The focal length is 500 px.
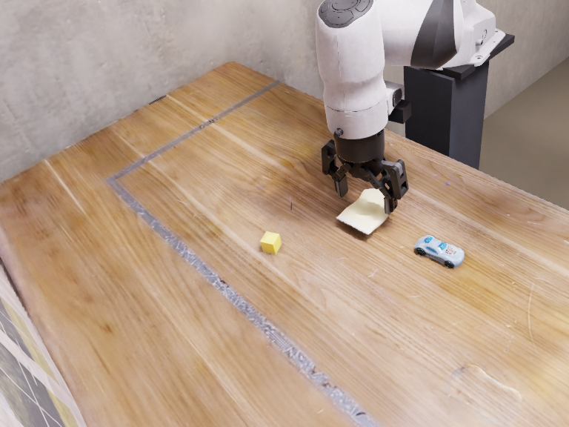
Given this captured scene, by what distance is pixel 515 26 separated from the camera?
2.212 meters

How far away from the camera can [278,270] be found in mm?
800

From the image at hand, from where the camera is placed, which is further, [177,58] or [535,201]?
[177,58]

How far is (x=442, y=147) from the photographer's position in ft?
4.110

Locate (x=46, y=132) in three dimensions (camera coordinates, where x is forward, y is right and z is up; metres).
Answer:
(1.177, -0.565, 0.192)

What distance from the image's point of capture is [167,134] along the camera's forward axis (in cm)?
117.0

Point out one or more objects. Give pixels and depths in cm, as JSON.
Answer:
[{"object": "yellow block", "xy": [267, 246], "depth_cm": 81.9}, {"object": "toy car", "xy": [443, 253], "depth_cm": 74.0}]

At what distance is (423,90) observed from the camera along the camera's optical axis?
1196 mm

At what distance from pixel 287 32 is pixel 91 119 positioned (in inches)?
24.55

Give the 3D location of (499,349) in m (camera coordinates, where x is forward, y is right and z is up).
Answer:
(0.633, 0.275, -0.174)

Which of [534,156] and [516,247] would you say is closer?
[516,247]

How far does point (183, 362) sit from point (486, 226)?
507mm

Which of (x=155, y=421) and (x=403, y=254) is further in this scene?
(x=403, y=254)

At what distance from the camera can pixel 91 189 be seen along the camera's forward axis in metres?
1.065

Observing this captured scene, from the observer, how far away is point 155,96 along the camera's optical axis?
130.6cm

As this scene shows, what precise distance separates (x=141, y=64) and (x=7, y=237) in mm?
529

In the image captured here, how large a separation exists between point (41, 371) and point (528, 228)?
0.717m

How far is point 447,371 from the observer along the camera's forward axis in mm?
625
